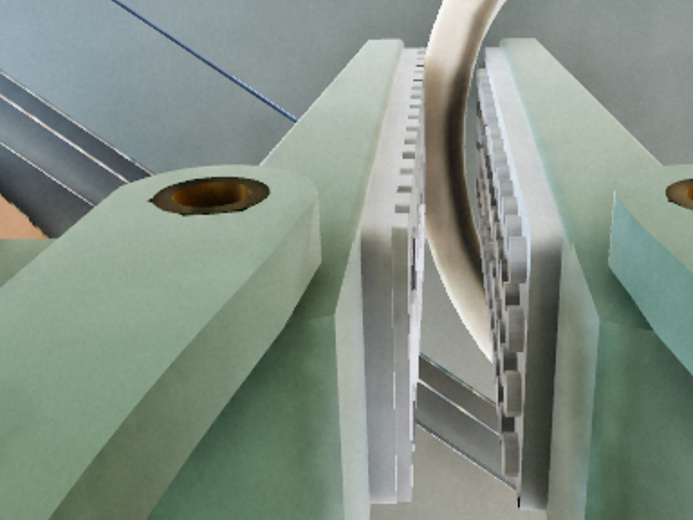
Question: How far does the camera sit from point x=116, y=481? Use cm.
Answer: 2.7 centimeters

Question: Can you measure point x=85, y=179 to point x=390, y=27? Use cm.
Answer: 7.8 centimeters

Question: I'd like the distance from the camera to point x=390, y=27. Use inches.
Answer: 6.5 inches

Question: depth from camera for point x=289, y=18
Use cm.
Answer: 16.8 centimeters

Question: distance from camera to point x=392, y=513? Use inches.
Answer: 8.6 inches

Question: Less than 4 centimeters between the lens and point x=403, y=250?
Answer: No

